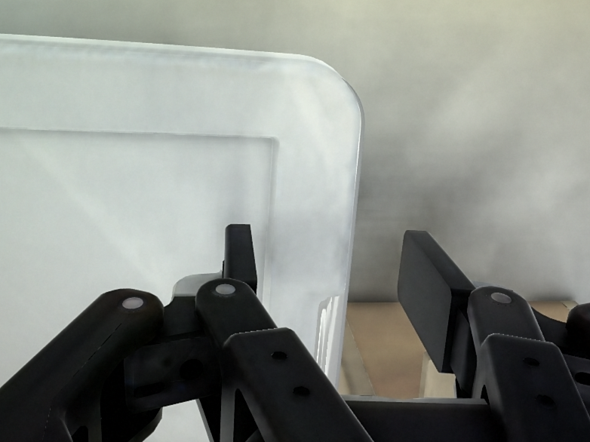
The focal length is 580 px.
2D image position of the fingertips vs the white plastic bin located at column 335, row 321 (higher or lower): higher
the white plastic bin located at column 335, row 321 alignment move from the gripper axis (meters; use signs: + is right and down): (0.01, 0.03)
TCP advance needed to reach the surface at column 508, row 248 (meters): 0.13
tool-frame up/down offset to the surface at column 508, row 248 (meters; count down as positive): 0.06
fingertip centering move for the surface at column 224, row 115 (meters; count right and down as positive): (-0.03, -0.04)
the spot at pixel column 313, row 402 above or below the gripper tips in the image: below
